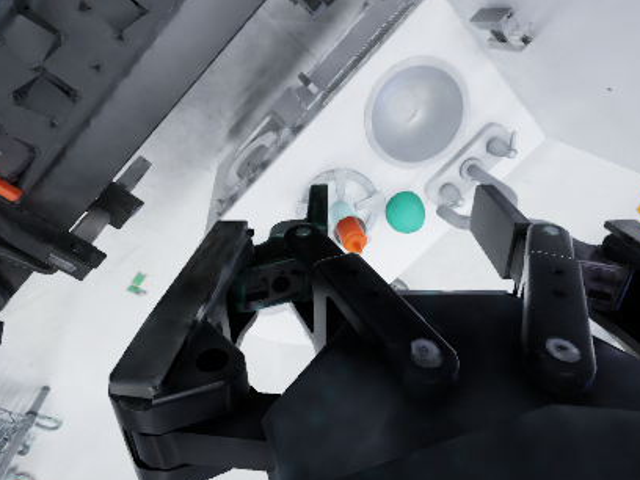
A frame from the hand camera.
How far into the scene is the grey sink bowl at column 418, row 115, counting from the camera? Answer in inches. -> 25.5 inches.
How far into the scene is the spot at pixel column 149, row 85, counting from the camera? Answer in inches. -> 11.3 inches.
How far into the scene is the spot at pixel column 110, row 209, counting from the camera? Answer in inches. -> 14.7 inches.
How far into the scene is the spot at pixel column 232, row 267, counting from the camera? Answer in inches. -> 4.2 inches.
